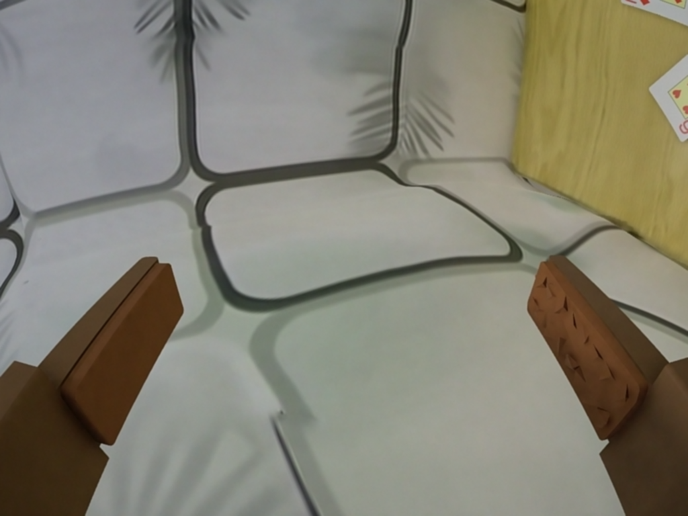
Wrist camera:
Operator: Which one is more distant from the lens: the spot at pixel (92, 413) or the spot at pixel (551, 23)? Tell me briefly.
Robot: The spot at pixel (551, 23) is the farther one.
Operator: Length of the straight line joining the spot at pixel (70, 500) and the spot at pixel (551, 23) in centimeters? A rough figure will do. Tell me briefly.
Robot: Estimated: 49 centimeters.
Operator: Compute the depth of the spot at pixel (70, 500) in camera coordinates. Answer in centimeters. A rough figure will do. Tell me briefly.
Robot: Maybe 3 centimeters.
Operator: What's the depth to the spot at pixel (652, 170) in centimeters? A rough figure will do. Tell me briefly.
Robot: 24 centimeters.
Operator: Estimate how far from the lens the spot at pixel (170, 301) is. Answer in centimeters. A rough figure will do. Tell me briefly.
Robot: Its depth is about 6 centimeters.
